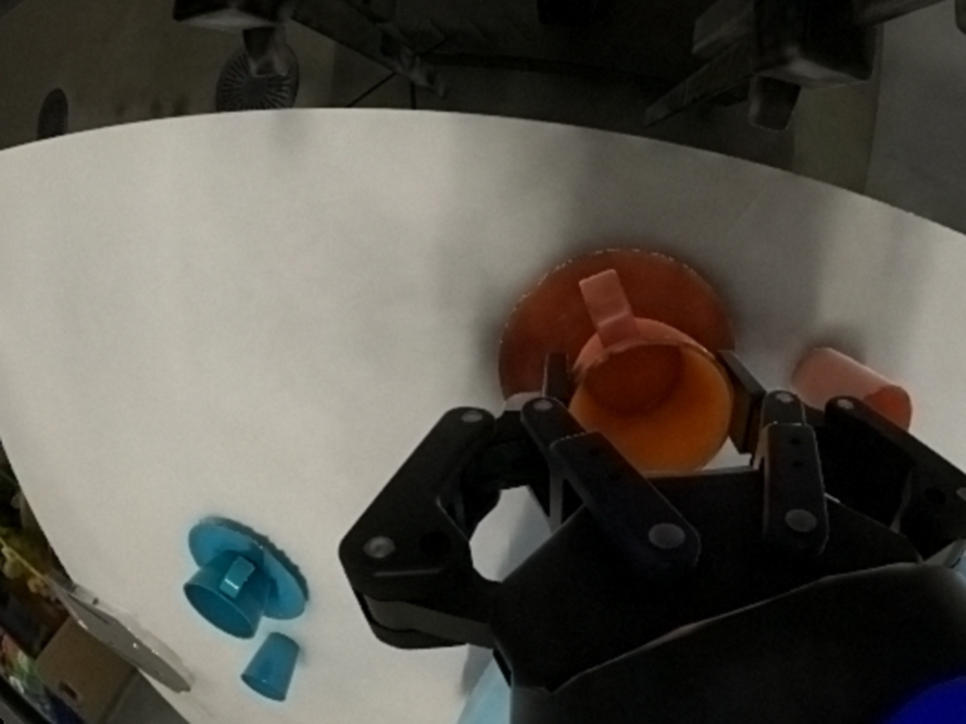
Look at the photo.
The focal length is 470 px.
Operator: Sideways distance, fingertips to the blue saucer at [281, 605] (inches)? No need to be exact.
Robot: 9 in left
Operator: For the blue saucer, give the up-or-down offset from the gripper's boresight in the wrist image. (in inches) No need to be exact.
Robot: 8 in down
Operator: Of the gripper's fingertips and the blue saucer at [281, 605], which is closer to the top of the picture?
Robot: the gripper's fingertips
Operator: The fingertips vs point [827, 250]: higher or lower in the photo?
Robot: lower
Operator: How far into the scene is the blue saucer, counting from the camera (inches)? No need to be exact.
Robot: 10 in
